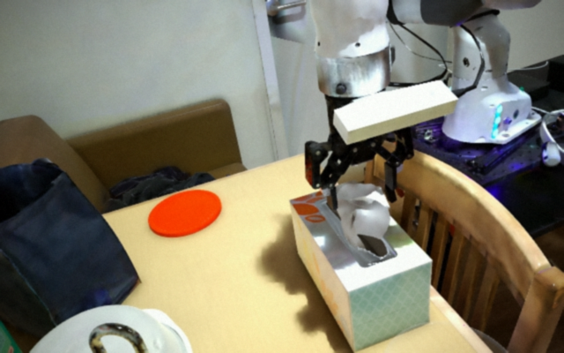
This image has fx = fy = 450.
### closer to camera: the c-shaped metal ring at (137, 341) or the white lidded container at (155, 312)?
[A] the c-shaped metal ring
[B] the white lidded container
[A] the c-shaped metal ring

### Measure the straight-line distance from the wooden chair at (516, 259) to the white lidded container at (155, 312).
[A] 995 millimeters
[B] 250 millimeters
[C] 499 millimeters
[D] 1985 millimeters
[C] 499 millimeters

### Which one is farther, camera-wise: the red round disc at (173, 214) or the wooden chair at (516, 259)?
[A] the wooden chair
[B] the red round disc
[B] the red round disc

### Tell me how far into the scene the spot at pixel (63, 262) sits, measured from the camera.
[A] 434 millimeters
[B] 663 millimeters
[B] 663 millimeters

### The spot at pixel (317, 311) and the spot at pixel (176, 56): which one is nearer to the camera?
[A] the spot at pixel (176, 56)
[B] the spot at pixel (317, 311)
[B] the spot at pixel (317, 311)

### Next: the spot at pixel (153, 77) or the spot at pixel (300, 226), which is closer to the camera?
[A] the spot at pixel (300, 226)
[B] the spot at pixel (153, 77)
[A] the spot at pixel (300, 226)

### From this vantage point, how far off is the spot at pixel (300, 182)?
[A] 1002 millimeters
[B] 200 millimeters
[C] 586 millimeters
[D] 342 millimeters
[A] 1002 millimeters

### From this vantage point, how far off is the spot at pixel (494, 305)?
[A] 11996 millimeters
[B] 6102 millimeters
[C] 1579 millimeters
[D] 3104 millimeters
[C] 1579 millimeters

